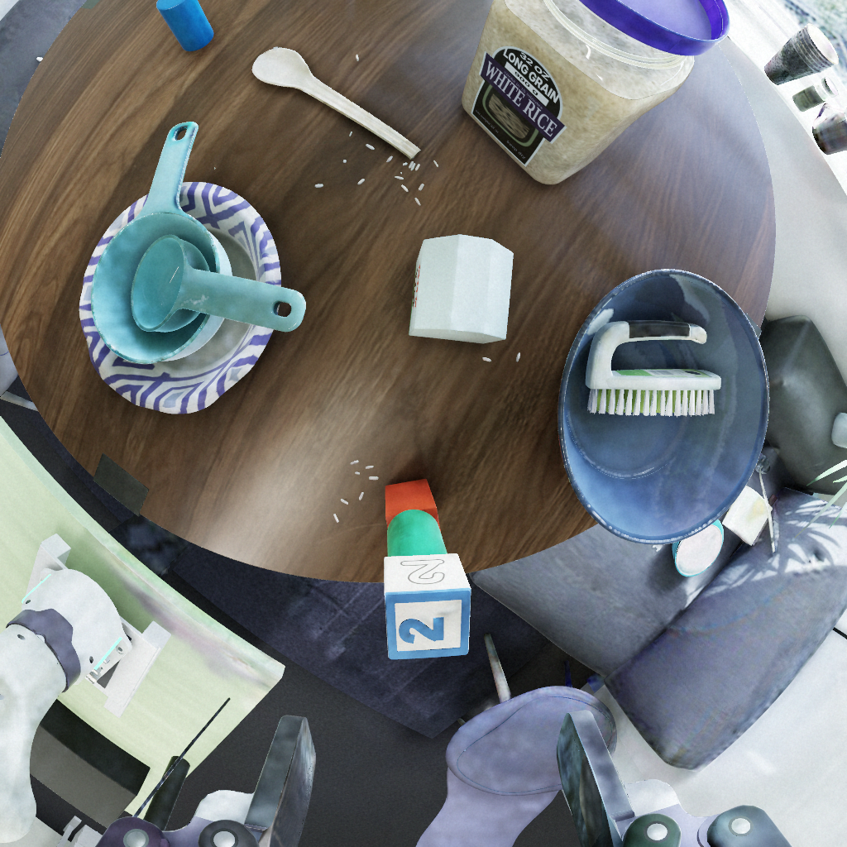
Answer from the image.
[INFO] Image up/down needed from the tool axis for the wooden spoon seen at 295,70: Up.
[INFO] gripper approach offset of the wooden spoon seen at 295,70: 19 cm.
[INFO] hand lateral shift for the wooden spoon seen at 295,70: Left: 10 cm.
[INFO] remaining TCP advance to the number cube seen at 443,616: 5 cm.
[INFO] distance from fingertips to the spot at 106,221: 38 cm.
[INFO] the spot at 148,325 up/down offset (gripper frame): Up: 12 cm.
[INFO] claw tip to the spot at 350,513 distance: 20 cm.
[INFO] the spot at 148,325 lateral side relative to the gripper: Left.
